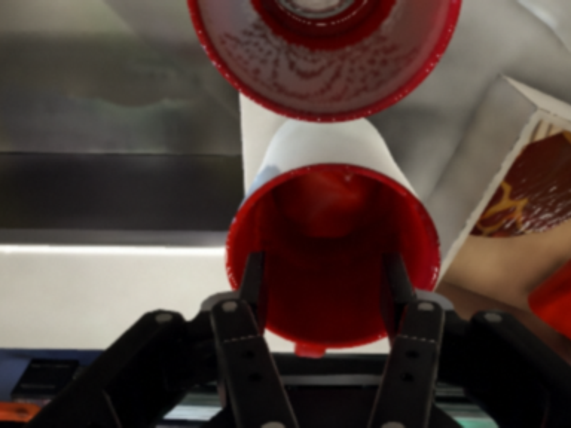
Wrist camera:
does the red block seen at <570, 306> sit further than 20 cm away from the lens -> yes
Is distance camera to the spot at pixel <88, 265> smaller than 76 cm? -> yes
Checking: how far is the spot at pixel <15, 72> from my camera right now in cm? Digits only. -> 48.7
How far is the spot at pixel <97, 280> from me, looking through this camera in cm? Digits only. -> 37.4
